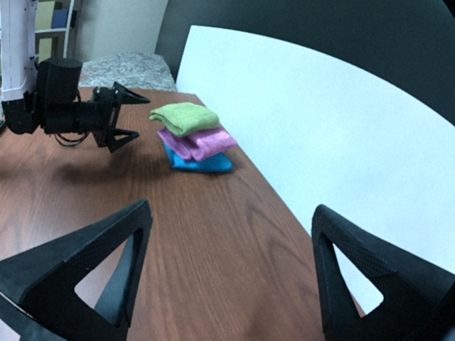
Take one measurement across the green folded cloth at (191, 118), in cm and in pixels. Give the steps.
Real size ≈ 13.4 cm
Endpoints: (162, 122), (218, 115)
Size in the image = √((218 - 162)² + (122 - 115)²) = 56 px
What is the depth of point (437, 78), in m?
0.172
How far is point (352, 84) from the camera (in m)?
0.311
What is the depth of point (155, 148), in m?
0.493
